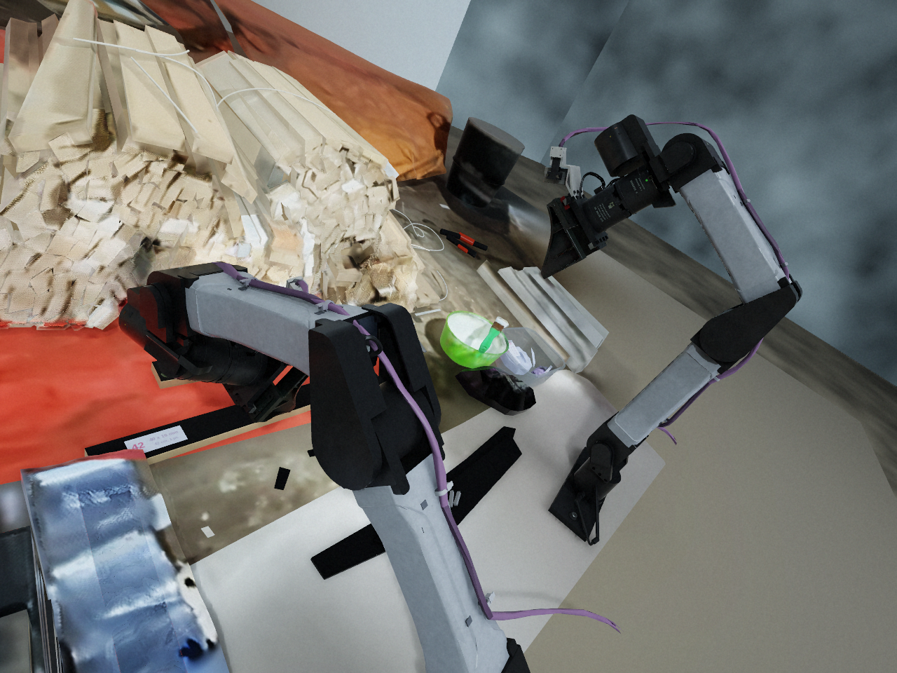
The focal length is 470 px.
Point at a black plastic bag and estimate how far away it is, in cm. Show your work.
Location: (478, 382)
Edge pixels: (463, 369), (530, 407)
Span in the image = sqrt((530 - 463)**2 + (407 - 369)**2) = 77 px
Physical span ~ 15.7 cm
Distance from the camera = focal length * physical span / span in the image = 470 * 15.7 / 77 = 95.8 cm
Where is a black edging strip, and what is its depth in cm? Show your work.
Location: (467, 479)
Edge pixels: (466, 459), (494, 485)
Span in the image = sqrt((494 - 466)**2 + (485 - 459)**2) = 38 px
Physical span ~ 6.3 cm
Distance from the camera = focal length * physical span / span in the image = 470 * 6.3 / 38 = 77.9 cm
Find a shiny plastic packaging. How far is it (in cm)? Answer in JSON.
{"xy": [113, 531], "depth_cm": 47.4}
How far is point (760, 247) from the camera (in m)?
0.61
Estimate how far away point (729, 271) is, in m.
0.63
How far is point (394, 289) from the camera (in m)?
0.98
